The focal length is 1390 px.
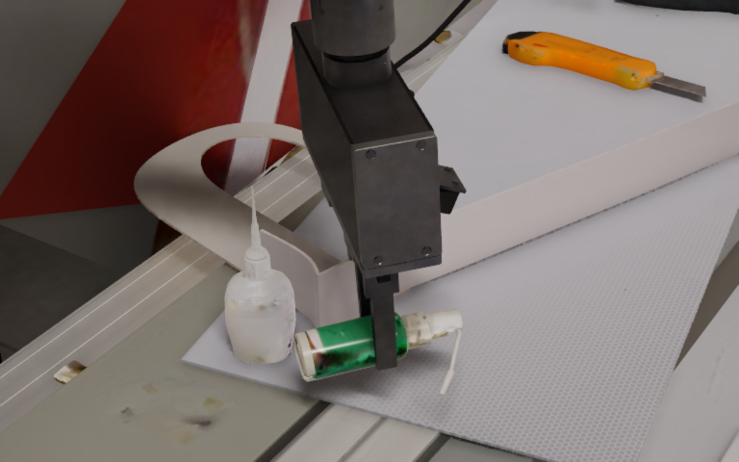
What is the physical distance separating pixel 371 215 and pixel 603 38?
710mm

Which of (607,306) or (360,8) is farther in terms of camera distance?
(607,306)

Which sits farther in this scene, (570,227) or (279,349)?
(570,227)

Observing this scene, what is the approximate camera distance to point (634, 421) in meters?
0.87

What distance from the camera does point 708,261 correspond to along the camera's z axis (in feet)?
3.34

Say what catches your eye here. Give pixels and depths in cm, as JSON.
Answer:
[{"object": "orange utility knife", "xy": [530, 47], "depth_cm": 128.9}, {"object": "white glue bottle", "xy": [268, 296], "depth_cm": 88.7}, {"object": "green bottle", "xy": [344, 357], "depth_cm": 82.5}, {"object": "black cord", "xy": [436, 34], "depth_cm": 150.5}]

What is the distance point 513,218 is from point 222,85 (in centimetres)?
142.3

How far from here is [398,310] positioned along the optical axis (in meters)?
0.97

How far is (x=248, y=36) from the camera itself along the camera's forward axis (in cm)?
228.7

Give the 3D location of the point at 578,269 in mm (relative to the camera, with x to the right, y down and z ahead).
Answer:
(152, 28, 1010)

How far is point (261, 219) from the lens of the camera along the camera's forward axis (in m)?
1.07

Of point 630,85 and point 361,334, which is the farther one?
point 630,85

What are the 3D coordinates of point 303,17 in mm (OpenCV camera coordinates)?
(-104, -338, 2202)

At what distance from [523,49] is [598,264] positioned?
0.34 m

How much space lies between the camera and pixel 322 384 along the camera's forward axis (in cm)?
90.1

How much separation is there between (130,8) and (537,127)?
54.04 inches

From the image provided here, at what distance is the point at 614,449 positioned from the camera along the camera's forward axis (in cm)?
84.4

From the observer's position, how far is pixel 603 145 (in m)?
1.17
